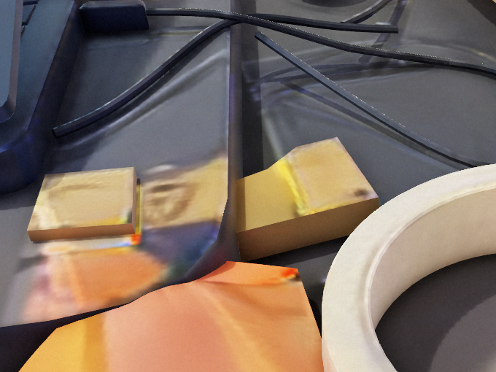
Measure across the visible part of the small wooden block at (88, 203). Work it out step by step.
Real size ≈ 2.5 cm
Edge pixels: (34, 207), (136, 200)
Size in the image = sqrt((136 - 34)^2 + (207 - 200)^2) = 102 px
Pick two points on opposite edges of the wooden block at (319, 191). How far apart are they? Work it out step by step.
Real size ≈ 3.7 cm
Edge pixels: (236, 213), (366, 179)
Size in the image = sqrt((366 - 236)^2 + (213 - 179)^2) = 134 px
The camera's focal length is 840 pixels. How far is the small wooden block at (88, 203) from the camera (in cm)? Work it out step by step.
Distance = focal length * real size / size in the image = 840 * 2.5 / 102 = 20.6 cm
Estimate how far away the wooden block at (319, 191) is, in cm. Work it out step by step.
Distance = focal length * real size / size in the image = 840 * 3.7 / 134 = 23.2 cm
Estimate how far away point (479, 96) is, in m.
0.285
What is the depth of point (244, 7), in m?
0.363
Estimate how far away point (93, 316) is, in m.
0.183
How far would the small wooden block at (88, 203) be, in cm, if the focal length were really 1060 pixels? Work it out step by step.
Distance = focal length * real size / size in the image = 1060 * 2.5 / 102 = 26.0 cm
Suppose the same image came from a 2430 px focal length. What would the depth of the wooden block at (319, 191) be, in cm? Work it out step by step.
Distance = focal length * real size / size in the image = 2430 * 3.7 / 134 = 67.1 cm
